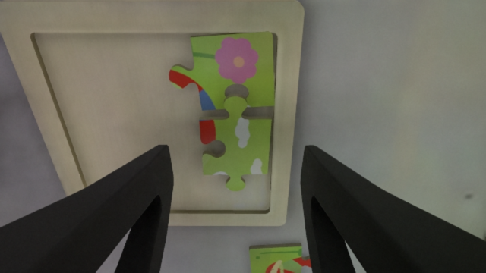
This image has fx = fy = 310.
* **pixel column 120, row 69 ahead of fingertips along the gripper's axis (centimetres):** 4.0
* **gripper tip distance to pixel column 313, row 113 (centimetres):** 5.3
* **fingertip-to-pixel column 171, row 117 lateral offset (centimetres; use signs: + is right):** -2.8
